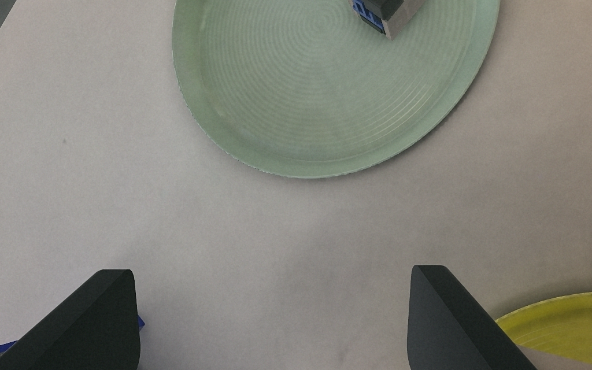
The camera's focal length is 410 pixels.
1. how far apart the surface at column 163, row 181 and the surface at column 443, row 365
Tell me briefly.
About 0.242 metres.
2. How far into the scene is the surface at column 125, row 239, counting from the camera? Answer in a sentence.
That's 0.283 metres.
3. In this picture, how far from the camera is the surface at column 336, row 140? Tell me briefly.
Approximately 0.233 metres.
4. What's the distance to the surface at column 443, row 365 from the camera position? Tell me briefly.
Maybe 0.063 metres.
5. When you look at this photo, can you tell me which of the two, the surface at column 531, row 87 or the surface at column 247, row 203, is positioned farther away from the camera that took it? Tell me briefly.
Probably the surface at column 247, row 203.
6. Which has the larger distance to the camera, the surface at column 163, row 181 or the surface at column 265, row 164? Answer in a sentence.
The surface at column 163, row 181 is deeper.
